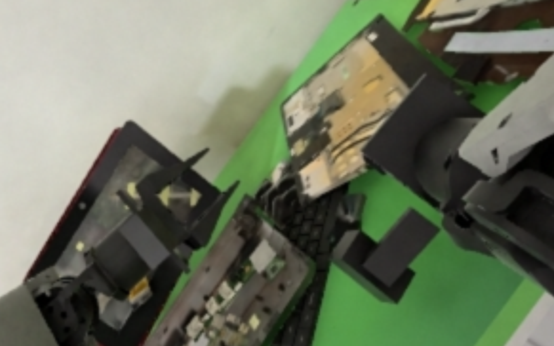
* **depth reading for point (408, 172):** 32.3 centimetres
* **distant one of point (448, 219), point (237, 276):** point (237, 276)
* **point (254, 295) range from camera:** 48.8 centimetres
